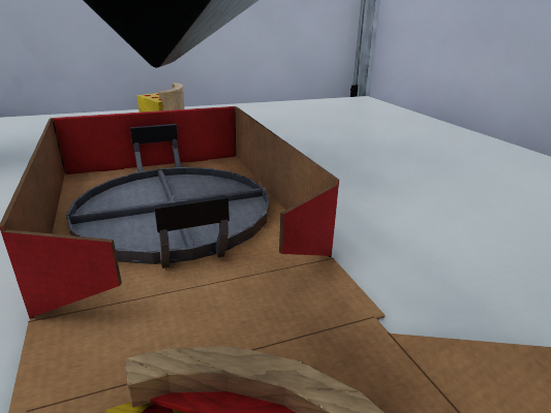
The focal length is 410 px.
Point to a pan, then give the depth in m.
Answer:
[213,220], 0.262 m

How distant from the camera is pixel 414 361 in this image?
0.684ft

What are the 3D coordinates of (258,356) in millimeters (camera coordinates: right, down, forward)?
(-6, 53, 143)

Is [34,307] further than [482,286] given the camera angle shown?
No

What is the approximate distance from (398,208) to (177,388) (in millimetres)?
290

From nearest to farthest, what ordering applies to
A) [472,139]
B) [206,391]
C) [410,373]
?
[206,391]
[410,373]
[472,139]

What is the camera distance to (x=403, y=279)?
27.8 cm

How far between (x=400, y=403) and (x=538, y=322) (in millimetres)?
115

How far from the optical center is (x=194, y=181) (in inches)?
16.32

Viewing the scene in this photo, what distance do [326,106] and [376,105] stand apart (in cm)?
10.2

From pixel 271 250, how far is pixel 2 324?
6.78 inches

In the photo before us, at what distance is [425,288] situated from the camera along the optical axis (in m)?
0.269

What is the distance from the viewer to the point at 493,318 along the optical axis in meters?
0.244

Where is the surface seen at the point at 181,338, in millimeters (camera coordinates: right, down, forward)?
(-51, 72, 220)

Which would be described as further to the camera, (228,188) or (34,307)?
(228,188)

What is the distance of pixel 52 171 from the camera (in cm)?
36.2

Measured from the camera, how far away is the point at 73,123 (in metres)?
0.413

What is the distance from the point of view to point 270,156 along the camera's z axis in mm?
382
